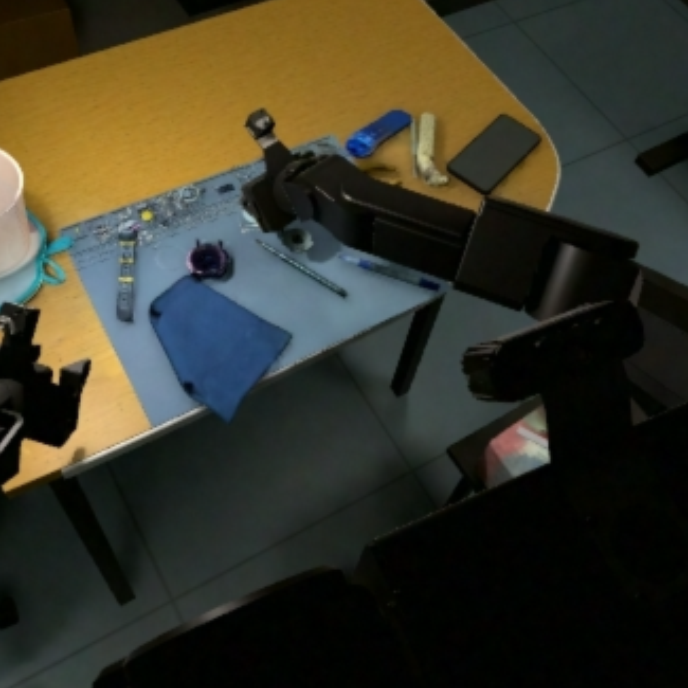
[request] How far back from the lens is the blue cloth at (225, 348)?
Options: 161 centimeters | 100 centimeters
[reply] 100 centimeters
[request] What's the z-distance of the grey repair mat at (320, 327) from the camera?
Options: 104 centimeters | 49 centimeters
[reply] 104 centimeters
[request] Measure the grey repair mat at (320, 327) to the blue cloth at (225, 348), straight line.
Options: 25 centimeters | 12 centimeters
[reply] 12 centimeters
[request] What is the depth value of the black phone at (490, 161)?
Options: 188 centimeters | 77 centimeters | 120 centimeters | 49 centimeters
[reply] 120 centimeters
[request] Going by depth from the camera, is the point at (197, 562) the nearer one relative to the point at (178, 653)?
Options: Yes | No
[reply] No
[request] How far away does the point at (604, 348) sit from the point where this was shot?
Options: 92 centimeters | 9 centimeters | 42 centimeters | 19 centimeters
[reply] 42 centimeters
